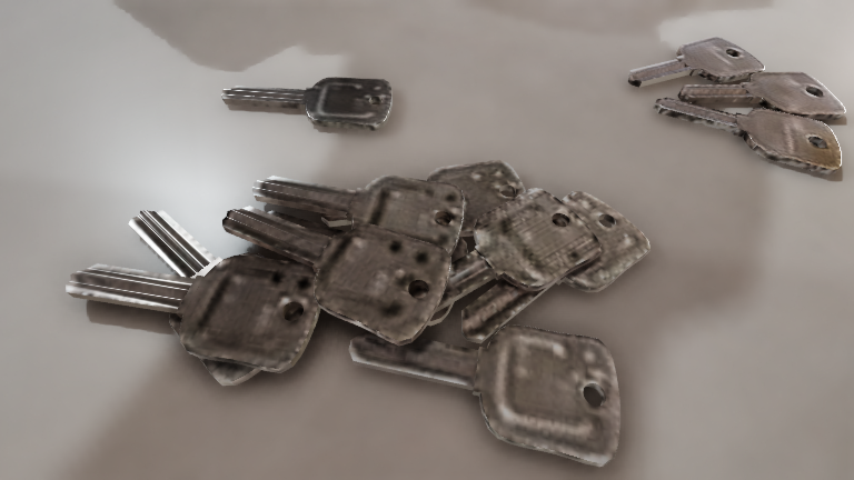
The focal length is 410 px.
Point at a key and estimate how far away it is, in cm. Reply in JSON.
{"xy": [800, 131], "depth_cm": 11.2}
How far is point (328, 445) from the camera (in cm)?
6.6
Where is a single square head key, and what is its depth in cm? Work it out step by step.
Position in the image: (319, 99)
Edges: (221, 97), (391, 105)
Apparent size = sqrt((391 - 221)^2 + (105 - 97)^2) = 170 px
Actual size ≈ 4.6 cm
Distance = focal length * actual size / apparent size = 410 * 4.6 / 170 = 11.1 cm
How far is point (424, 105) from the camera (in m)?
0.12
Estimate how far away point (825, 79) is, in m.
0.13
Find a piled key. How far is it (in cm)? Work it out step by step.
Position in the image: (250, 295)
Edges: (70, 281), (316, 322)
Apparent size = sqrt((316 - 70)^2 + (322 - 281)^2) = 249 px
Actual size ≈ 4.7 cm
Distance = focal length * actual size / apparent size = 410 * 4.7 / 249 = 7.7 cm
